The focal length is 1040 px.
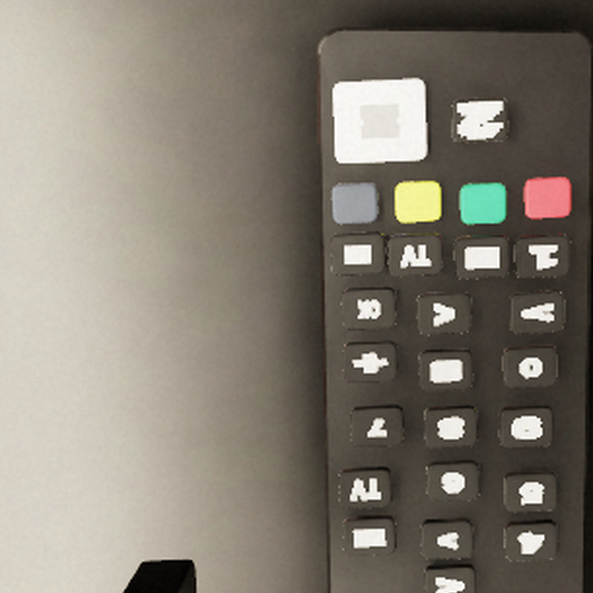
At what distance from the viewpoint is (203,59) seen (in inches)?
6.99

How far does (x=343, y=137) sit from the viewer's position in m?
0.160

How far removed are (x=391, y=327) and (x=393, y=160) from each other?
27 millimetres

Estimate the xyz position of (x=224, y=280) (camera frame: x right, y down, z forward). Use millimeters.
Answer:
(-12, -3, 184)

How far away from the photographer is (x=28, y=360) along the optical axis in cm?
19.0

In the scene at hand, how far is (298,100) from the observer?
177 millimetres

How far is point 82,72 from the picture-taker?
18.0cm

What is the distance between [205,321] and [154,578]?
2.29 inches

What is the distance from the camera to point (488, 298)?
0.535 ft

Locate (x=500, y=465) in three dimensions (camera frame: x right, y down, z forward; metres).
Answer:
(0.033, 0.028, 0.168)

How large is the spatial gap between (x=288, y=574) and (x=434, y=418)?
0.047 m

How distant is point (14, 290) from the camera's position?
188 millimetres

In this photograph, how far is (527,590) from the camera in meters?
0.171

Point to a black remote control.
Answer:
[488,304]
